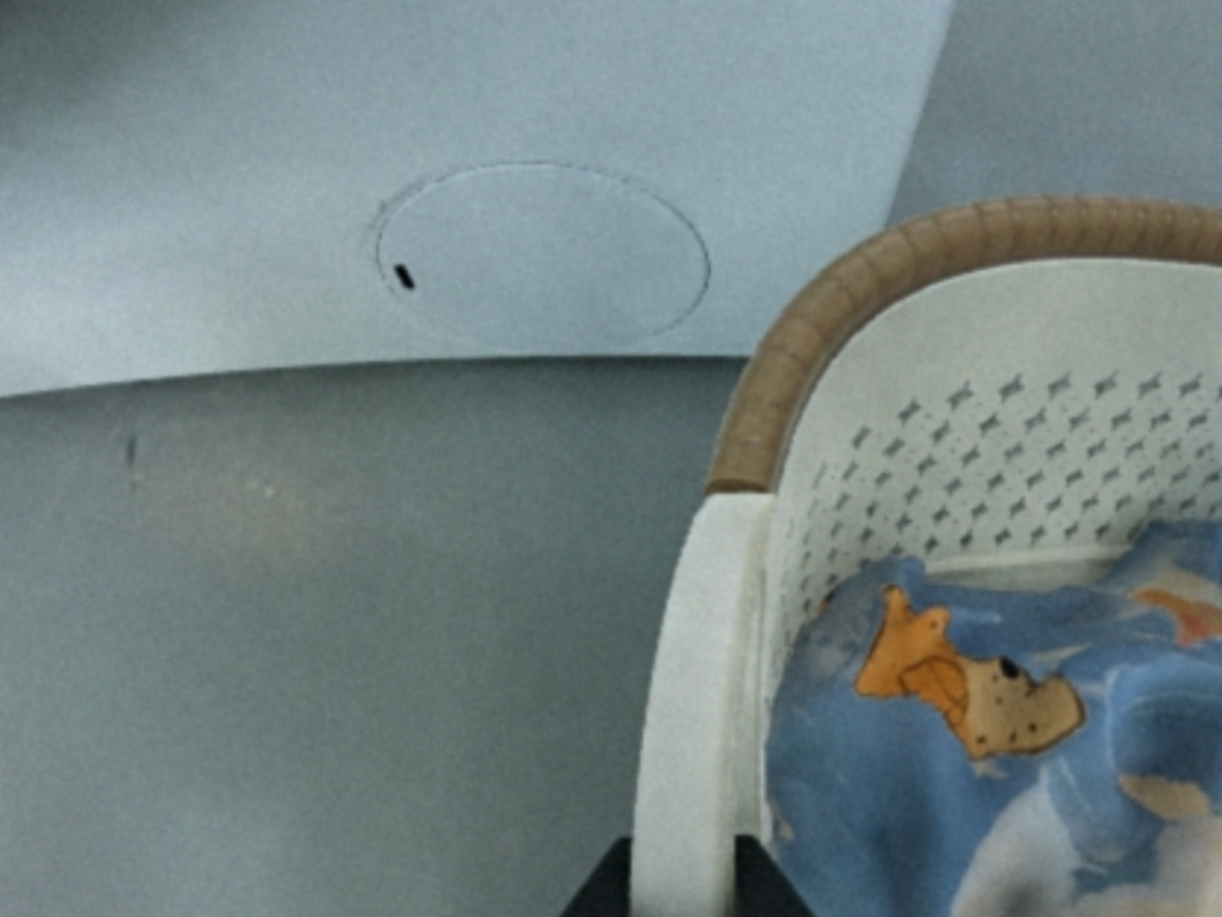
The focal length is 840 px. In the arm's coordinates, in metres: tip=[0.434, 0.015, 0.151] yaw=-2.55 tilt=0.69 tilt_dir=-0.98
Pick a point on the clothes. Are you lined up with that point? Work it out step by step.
Clothes: at (1094, 889)
Spot straight below the gripper: (691, 837)
Error right in the picture: about 0.083 m
Error up in the picture: about -0.013 m
Picture right, in the arm's axes = (cos(yaw), sin(yaw)) = (cos(-2.55), sin(-2.55)) = (-0.830, -0.558)
Picture up, in the arm's axes = (-sin(yaw), cos(yaw)) = (0.558, -0.830)
Move = error right * picture right + error up * picture up = 0.083 * (-0.830, -0.558) + (-0.013) * (0.558, -0.830) = (-0.076, -0.036) m
Target = tip + move = (0.434, 0.015) + (-0.076, -0.036) = (0.358, -0.021) m
Length of the move = sqrt((-0.076)^2 + (-0.036)^2) = 0.084 m
Lined up (within 0.02 m)? 0.084 >= 0.02, so no
